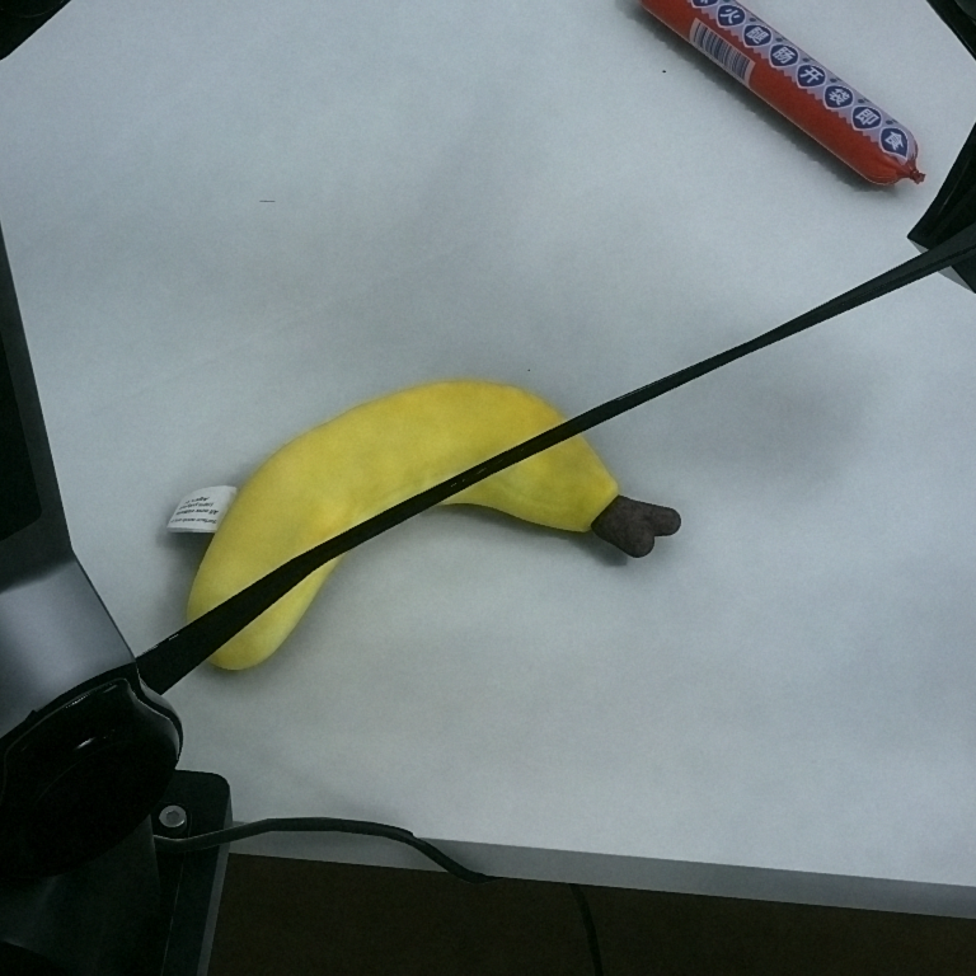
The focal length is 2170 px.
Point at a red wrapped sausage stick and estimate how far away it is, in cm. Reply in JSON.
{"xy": [777, 73], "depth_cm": 97.2}
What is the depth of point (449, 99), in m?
0.988
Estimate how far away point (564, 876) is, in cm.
77.6
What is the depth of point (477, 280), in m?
0.921
